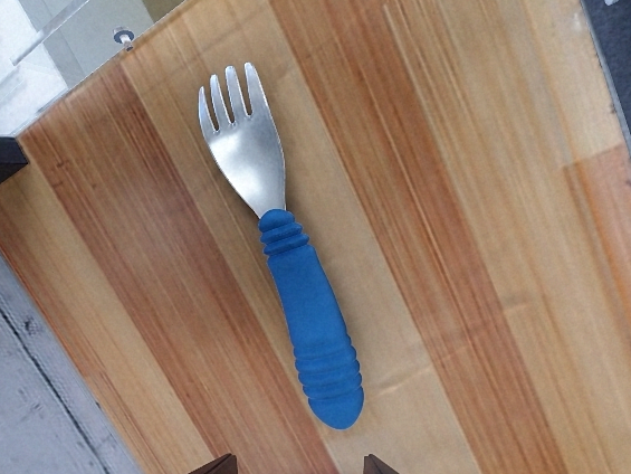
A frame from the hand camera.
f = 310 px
<question>Does the fork located at (285, 243) fall at a range of less than 5 cm from the camera? Return JSON.</question>
<answer>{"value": false}</answer>
<question>The surface at (220, 382) — depth? [cm] Return JSON.</question>
<answer>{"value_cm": 14.4}</answer>
<question>Say the depth of the surface at (349, 458). [cm] Return JSON.</question>
<answer>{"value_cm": 13.9}</answer>
<question>please estimate depth for the surface at (217, 58)
[cm] Return JSON.</question>
<answer>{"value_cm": 10.8}</answer>
<question>Now determine: the surface at (337, 50) or the surface at (145, 141), which is farther from the camera? Return JSON.</question>
<answer>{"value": "surface at (145, 141)"}</answer>
<question>What's the distance to the surface at (65, 328) from the camera position? [cm] Return JSON.</question>
<answer>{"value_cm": 15.7}</answer>
<question>Camera distance of the surface at (188, 273)? [cm] Return JSON.</question>
<answer>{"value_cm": 13.3}</answer>
